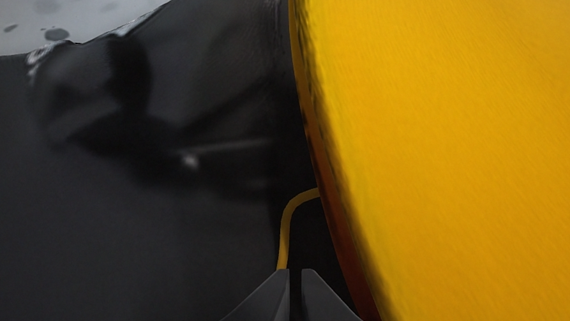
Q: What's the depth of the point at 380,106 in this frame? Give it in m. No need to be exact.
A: About 0.06m from the camera.
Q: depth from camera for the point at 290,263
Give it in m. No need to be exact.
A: Estimated at 0.11m.
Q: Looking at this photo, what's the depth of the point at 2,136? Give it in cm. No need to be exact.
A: Close to 15cm.
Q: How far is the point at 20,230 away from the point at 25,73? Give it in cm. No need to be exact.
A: Straight line: 9cm.
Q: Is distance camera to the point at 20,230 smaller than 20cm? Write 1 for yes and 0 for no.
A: 1
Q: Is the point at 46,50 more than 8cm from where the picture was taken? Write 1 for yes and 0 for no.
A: 1
